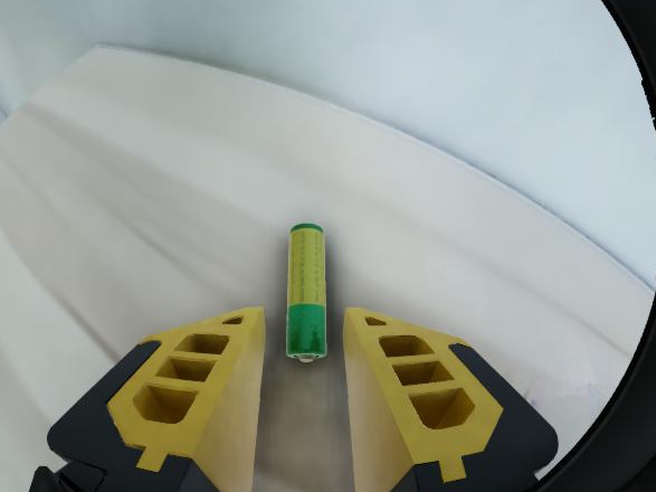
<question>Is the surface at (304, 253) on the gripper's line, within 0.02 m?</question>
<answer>yep</answer>
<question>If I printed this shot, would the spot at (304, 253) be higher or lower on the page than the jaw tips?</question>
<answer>higher</answer>
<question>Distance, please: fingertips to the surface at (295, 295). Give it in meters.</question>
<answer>~0.012 m</answer>
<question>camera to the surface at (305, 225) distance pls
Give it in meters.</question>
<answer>~0.119 m</answer>
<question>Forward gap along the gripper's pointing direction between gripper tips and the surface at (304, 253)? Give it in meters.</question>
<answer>~0.025 m</answer>
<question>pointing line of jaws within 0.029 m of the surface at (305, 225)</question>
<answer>yep</answer>
